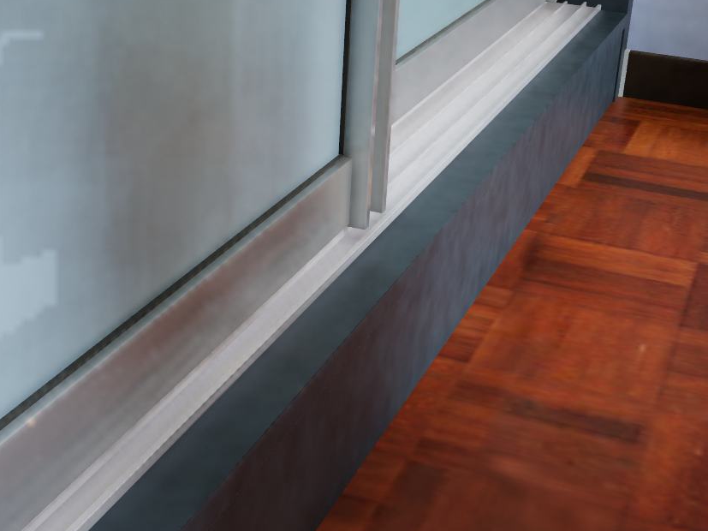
ok so pixel (260, 63) and pixel (591, 141), which one is further away from the camera in this shot
A. pixel (591, 141)
B. pixel (260, 63)
A
Pixel (205, 374) further away than pixel (667, 515)?
A. Yes
B. No
B
Which is more close to camera, pixel (387, 428) or pixel (656, 4)?
A. pixel (387, 428)
B. pixel (656, 4)
A
Estimate how far from the lens pixel (369, 410) is.
A. 17.8 inches
B. 11.7 inches
C. 27.2 inches
D. 7.7 inches
C
